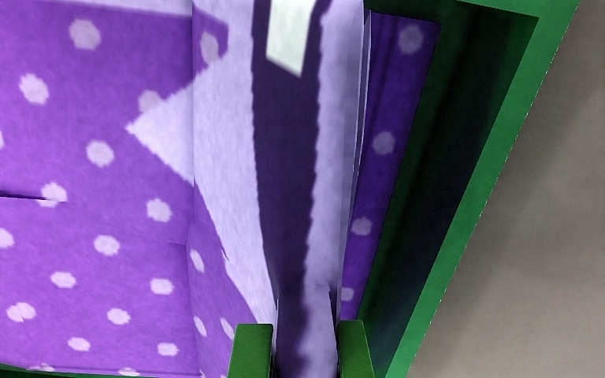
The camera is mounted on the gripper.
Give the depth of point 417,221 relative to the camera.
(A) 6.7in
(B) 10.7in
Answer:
(A)
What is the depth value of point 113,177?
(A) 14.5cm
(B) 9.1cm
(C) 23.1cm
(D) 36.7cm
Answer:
(A)
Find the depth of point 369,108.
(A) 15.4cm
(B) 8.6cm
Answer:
(A)
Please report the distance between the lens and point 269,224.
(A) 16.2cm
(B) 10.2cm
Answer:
(B)
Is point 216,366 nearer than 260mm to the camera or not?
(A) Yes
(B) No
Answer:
(A)
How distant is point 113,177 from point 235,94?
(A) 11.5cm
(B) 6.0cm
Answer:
(B)
